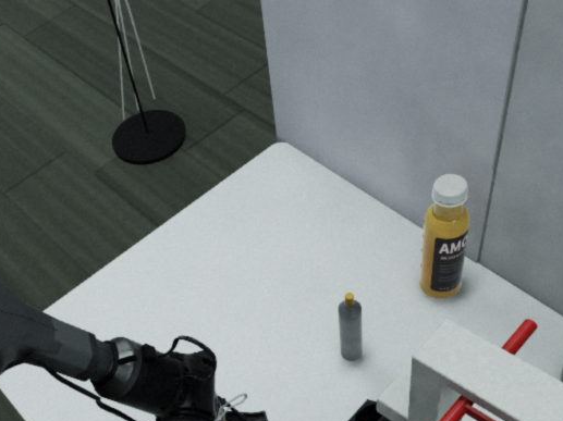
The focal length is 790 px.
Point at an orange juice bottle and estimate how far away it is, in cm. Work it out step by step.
Location: (445, 258)
Edges: (422, 244), (465, 250)
Size in pixels = sqrt((465 - 422)**2 + (250 - 244)**2) = 43 px
Real size ~ 5.2 cm
Depth = focal length * real size / size in pixels = 790 * 5.2 / 43 = 95.5 cm
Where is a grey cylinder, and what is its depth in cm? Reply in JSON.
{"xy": [347, 338], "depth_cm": 98.7}
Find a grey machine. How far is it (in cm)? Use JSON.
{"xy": [449, 369], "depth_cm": 64.7}
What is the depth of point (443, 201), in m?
0.920
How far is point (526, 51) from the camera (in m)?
0.795
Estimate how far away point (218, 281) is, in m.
1.152
